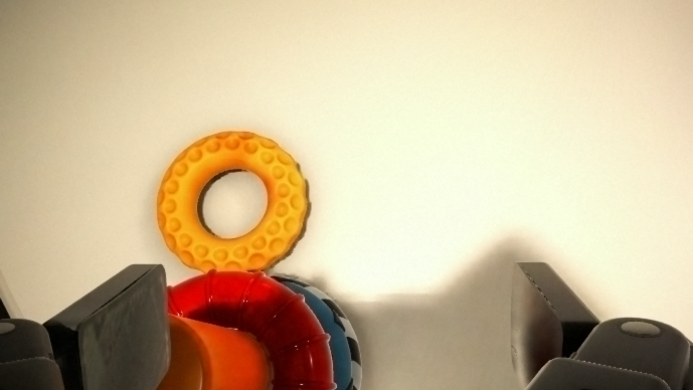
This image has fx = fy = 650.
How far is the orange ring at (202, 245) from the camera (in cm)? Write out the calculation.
True size ~ 8.6 cm
Opposite edges: (157, 203), (306, 200)
Size in pixels = sqrt((306 - 157)**2 + (203 - 200)**2) = 149 px
Depth = focal length * true size / size in pixels = 650 * 8.6 / 149 = 37.5 cm
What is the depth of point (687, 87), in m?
0.410
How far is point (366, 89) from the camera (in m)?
0.414
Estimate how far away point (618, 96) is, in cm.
41.0
